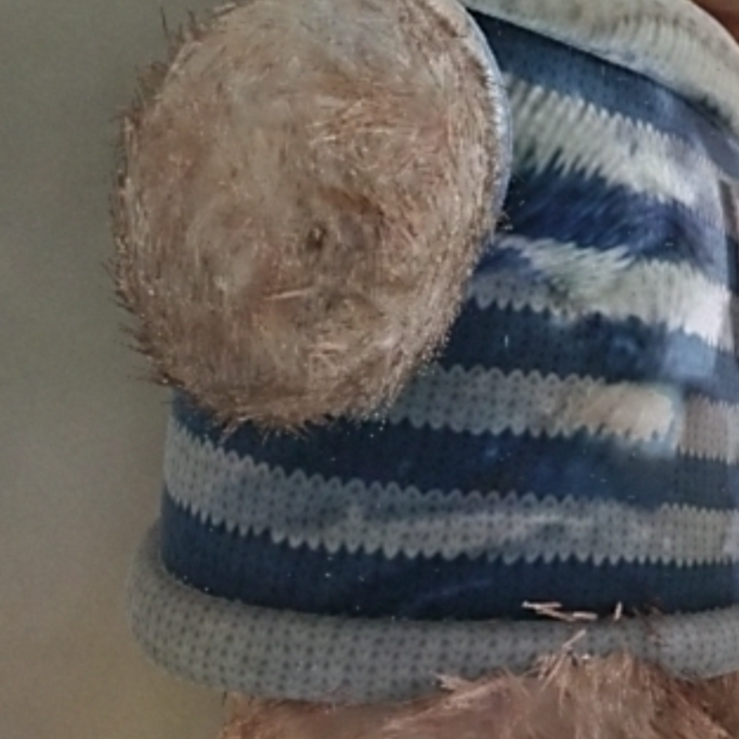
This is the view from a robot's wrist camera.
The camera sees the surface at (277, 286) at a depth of 12.5 centimeters.
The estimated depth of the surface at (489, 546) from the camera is 18.1 centimeters.
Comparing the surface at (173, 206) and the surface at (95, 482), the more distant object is the surface at (95, 482).
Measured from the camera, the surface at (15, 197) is 25.9 centimeters away.
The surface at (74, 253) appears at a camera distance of 26.4 centimeters.
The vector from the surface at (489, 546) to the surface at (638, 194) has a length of 4.5 centimeters.
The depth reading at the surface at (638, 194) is 17.9 centimeters.
